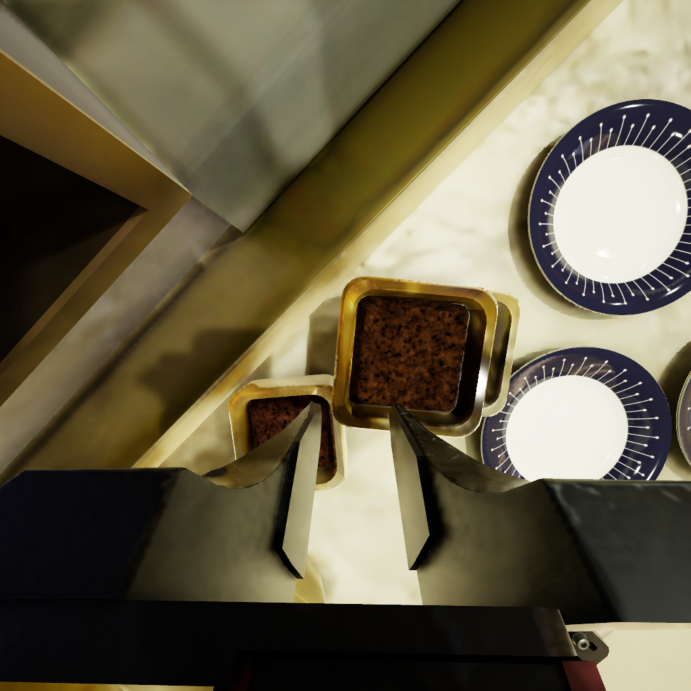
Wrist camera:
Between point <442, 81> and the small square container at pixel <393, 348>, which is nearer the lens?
Point <442, 81>.
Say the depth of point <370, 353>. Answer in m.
About 0.186 m.
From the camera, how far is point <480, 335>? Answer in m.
About 0.177 m.
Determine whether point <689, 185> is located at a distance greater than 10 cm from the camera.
Yes.
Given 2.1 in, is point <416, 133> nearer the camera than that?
No.
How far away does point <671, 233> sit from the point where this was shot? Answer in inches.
About 9.2 in.
